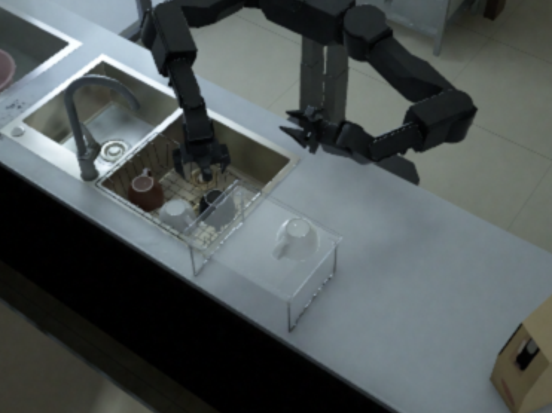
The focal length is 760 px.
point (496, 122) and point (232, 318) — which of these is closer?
point (232, 318)

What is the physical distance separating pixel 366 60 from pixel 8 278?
1.660 m

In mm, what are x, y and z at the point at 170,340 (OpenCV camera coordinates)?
(-319, 407, 2310)

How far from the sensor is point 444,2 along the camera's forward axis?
3.498 metres

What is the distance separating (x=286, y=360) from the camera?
1874mm

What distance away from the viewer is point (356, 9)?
2077 mm

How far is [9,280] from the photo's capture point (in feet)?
9.616

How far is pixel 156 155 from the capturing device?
7.301 feet

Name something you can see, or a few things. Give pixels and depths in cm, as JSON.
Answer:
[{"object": "clear acrylic shelf riser", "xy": [232, 239], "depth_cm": 180.8}, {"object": "tap spout", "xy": [95, 80], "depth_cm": 184.9}, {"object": "white mug", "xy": [293, 245], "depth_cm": 173.5}]

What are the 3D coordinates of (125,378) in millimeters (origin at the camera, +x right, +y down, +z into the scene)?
(-522, 597, 2662)

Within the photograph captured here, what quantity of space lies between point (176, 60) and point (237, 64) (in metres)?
1.786

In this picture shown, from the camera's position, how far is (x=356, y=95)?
356.2cm

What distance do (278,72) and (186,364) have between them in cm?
175.8

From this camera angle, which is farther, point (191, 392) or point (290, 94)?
point (290, 94)

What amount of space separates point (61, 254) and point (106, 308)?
23.0 cm

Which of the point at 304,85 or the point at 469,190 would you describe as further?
the point at 469,190

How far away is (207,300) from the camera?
1931mm

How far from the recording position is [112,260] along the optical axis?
84.99 inches
